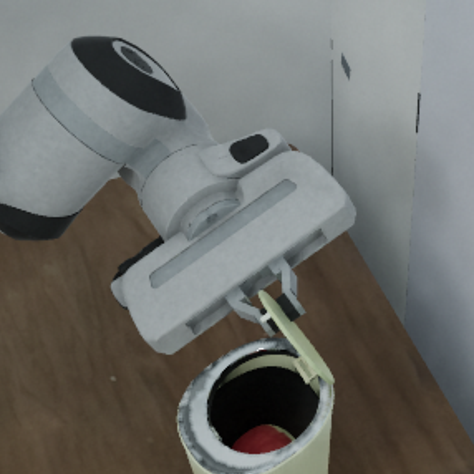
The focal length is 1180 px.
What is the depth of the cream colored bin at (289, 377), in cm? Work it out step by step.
Actual span ≈ 12.6 cm
Edges: (177, 420), (329, 432)
Span in pixels = √((329 − 177)² + (432 − 420)²) = 152 px
Depth = focal length × actual span ÷ span in pixels = 1180 × 12.6 ÷ 152 = 97.8 cm
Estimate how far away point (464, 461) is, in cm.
112.1
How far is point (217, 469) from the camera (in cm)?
93.3
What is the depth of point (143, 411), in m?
1.141
